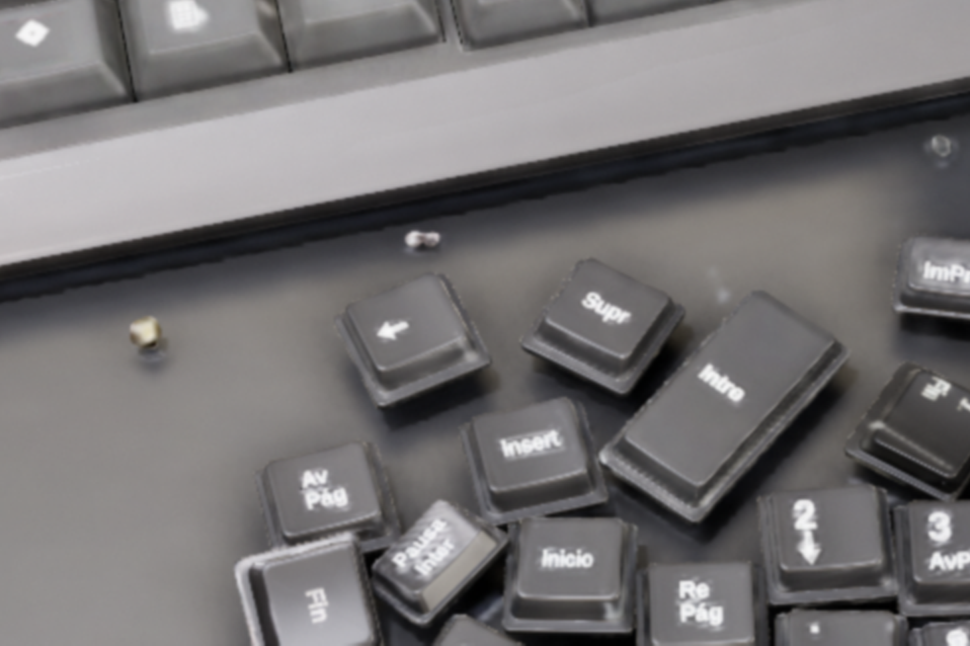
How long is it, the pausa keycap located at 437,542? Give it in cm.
1.8 cm
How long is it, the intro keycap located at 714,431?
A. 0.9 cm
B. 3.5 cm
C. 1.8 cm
B. 3.5 cm
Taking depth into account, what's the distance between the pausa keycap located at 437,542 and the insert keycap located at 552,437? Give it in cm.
2.3 cm
